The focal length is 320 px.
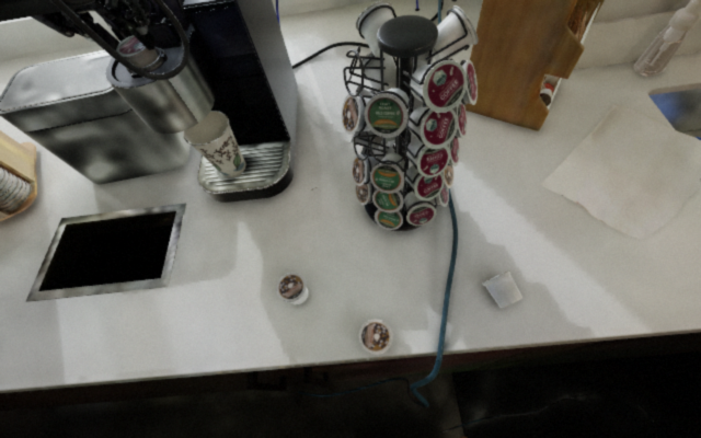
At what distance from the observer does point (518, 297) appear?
0.496m

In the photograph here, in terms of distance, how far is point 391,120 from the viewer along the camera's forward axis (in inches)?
14.26

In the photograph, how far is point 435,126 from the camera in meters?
0.374

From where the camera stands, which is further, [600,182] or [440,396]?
[440,396]

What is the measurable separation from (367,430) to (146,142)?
1.180 metres

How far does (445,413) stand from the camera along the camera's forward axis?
1.189 m

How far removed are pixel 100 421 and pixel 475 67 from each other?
181.9cm

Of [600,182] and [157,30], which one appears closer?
[157,30]

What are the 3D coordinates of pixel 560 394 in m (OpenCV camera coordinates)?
(0.762, 0.638, 1.171)

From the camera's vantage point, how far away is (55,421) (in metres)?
1.328

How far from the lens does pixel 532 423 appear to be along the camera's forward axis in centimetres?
114.0

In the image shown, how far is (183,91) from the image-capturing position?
1.552 feet

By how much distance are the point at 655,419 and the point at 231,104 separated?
1638 millimetres

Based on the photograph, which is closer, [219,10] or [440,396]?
[219,10]

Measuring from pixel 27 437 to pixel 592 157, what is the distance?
2.169 m

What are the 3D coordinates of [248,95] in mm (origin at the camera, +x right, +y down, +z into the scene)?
(-191, -229, 600)

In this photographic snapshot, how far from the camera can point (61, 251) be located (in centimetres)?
69.3
